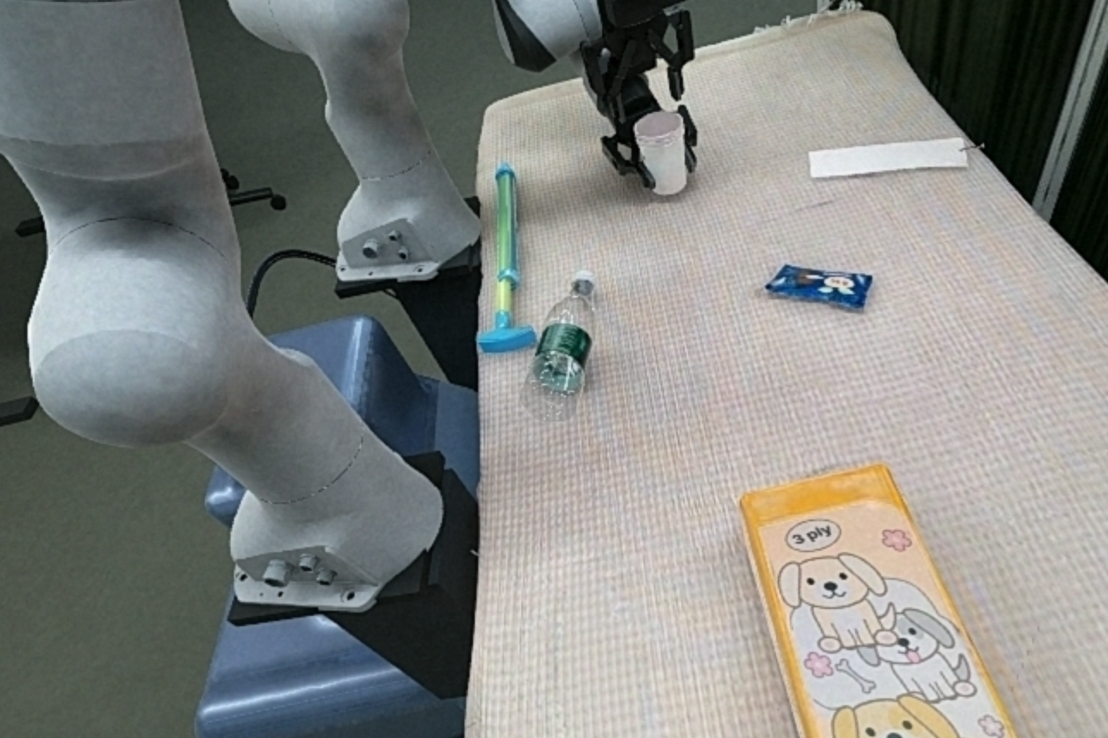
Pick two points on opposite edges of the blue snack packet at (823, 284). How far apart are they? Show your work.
Real span ≈ 11.0 cm
Edges: (776, 275), (866, 292)
Span in pixels = √((866 − 776)² + (292 − 275)²) = 92 px
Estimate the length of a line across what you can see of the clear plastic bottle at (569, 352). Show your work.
Real span ≈ 5.9 cm
Edges: (538, 342), (588, 359)
Span in pixels = √((588 − 538)² + (359 − 342)²) = 53 px
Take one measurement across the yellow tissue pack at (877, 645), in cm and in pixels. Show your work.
Real span ≈ 13.1 cm
Edges: (781, 673), (961, 621)
Span in pixels = √((961 − 781)² + (673 − 621)²) = 187 px
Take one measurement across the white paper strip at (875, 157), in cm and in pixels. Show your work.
Real span ≈ 20.5 cm
Edges: (810, 163), (965, 151)
Span in pixels = √((965 − 810)² + (163 − 151)²) = 155 px
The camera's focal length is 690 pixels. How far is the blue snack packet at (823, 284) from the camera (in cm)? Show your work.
Depth = focal length × real span ÷ span in pixels = 690 × 11.0 ÷ 92 = 82.5 cm
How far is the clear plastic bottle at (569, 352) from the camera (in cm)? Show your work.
Depth = focal length × real span ÷ span in pixels = 690 × 5.9 ÷ 53 = 76.8 cm
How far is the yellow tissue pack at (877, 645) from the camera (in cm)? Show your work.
Depth = focal length × real span ÷ span in pixels = 690 × 13.1 ÷ 187 = 48.3 cm
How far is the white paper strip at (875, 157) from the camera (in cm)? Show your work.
Depth = focal length × real span ÷ span in pixels = 690 × 20.5 ÷ 155 = 91.3 cm
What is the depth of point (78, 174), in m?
0.383
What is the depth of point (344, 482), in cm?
60.8
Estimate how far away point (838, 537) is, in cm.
54.1
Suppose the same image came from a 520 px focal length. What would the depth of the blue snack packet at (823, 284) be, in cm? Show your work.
Depth = focal length × real span ÷ span in pixels = 520 × 11.0 ÷ 92 = 62.2 cm
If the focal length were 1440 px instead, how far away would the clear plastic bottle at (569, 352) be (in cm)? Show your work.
Depth = focal length × real span ÷ span in pixels = 1440 × 5.9 ÷ 53 = 160.3 cm
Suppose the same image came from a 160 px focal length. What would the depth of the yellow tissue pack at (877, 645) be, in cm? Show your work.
Depth = focal length × real span ÷ span in pixels = 160 × 13.1 ÷ 187 = 11.2 cm
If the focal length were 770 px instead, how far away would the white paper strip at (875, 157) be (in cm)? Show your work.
Depth = focal length × real span ÷ span in pixels = 770 × 20.5 ÷ 155 = 101.8 cm
